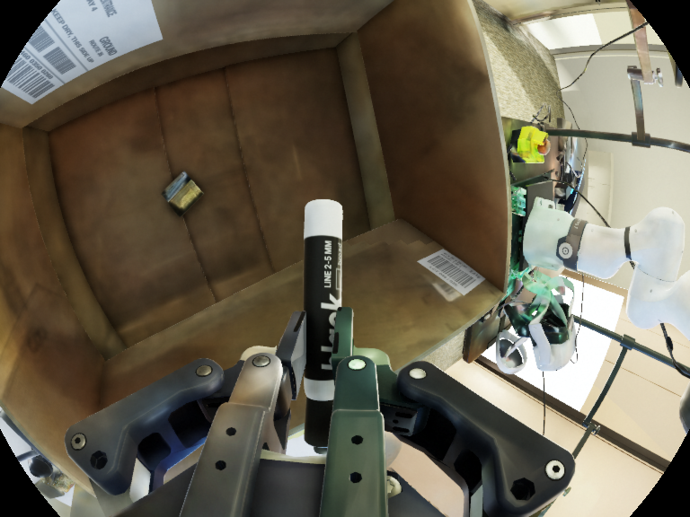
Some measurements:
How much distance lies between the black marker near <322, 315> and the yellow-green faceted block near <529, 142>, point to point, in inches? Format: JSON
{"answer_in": 22.3}

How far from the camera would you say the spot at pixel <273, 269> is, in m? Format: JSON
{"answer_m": 0.386}

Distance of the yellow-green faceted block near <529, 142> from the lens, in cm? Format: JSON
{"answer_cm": 42.0}

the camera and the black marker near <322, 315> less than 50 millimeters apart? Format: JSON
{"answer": false}

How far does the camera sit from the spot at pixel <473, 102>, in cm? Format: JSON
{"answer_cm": 19.5}

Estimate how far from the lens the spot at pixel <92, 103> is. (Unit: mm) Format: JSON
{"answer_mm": 177}

